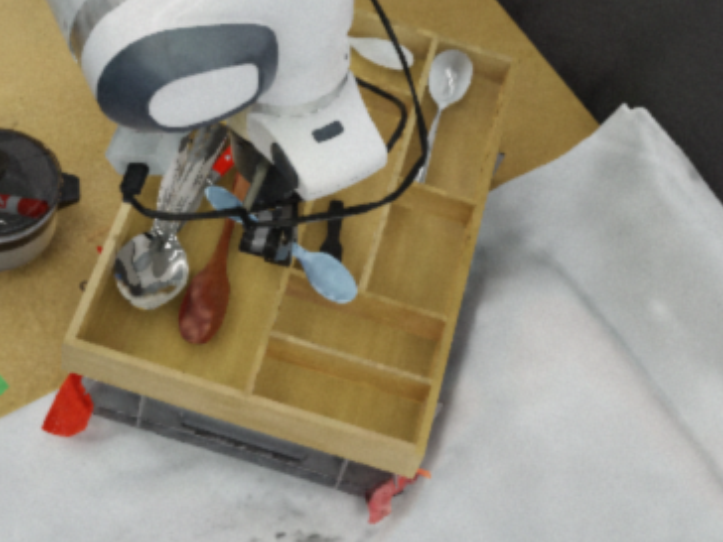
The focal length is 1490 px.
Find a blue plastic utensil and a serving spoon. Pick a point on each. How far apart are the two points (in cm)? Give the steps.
Blue plastic utensil: at (322, 272), depth ≈ 117.5 cm
Serving spoon: at (140, 272), depth ≈ 125.2 cm
Gap across the image ≈ 15.7 cm
Depth gap = 125.2 - 117.5 = 7.7 cm
Straight-line distance = √(gap across the image² + depth gap²) = √(15.7² + 7.7²) = 17.5 cm
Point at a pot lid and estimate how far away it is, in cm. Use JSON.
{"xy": [2, 161], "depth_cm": 133.4}
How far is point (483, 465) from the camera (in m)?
1.294
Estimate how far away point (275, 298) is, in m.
1.236
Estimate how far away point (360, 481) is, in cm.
130.5
